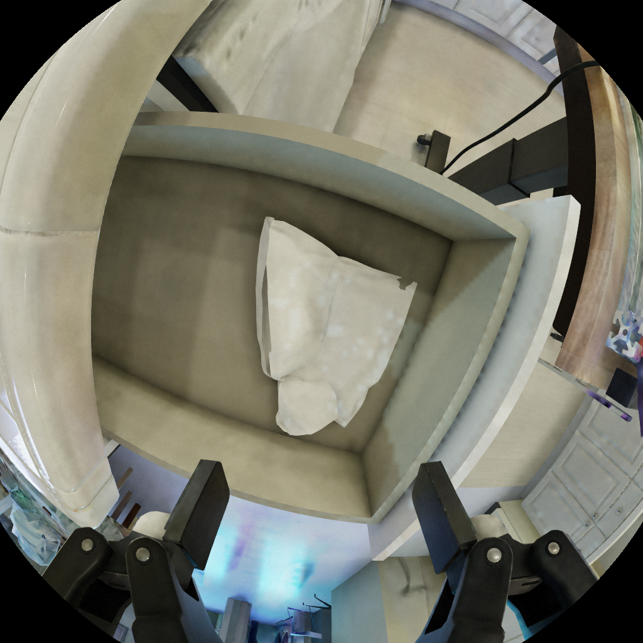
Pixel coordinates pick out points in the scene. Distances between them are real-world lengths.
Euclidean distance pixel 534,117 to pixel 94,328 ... 180.1 centimeters
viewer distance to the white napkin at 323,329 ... 23.7 centimeters
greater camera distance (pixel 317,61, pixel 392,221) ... Pixel 317,61
